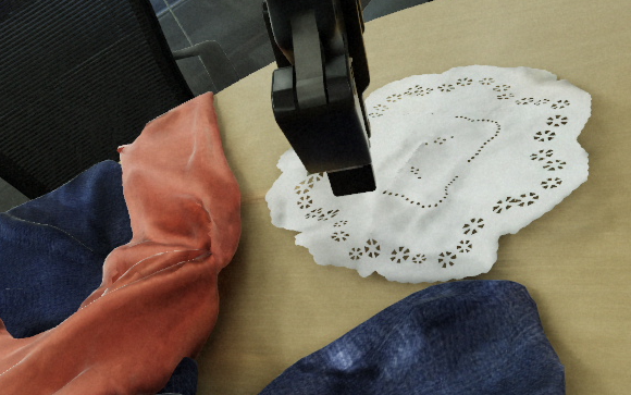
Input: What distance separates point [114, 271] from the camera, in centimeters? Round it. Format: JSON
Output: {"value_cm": 39}
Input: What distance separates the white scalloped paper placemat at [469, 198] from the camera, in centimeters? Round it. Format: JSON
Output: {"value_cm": 37}
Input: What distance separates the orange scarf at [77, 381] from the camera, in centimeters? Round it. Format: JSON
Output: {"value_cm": 30}
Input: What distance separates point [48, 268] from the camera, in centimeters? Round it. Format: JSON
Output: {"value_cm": 46}
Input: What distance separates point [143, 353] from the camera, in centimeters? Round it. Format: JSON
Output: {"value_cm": 32}
